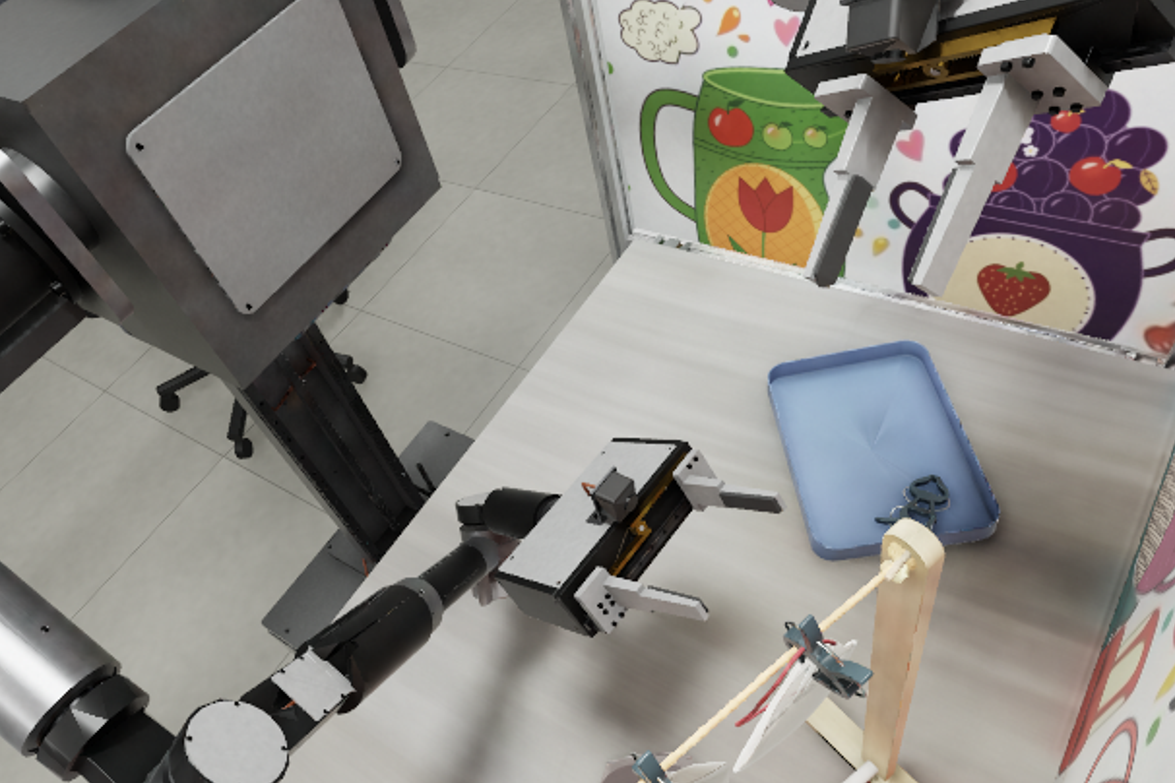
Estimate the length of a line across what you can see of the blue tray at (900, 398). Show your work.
True size ≈ 19.7 cm
Edges: (791, 476), (963, 428)
Apparent size = √((963 - 791)² + (476 - 428)²) = 179 px
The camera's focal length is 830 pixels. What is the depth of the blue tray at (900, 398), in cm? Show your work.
Depth = focal length × true size / apparent size = 830 × 19.7 / 179 = 91.3 cm
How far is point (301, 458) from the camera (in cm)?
118.6
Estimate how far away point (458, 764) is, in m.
0.858
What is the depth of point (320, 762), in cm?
89.5
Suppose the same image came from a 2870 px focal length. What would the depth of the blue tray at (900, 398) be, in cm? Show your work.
Depth = focal length × true size / apparent size = 2870 × 19.7 / 179 = 315.9 cm
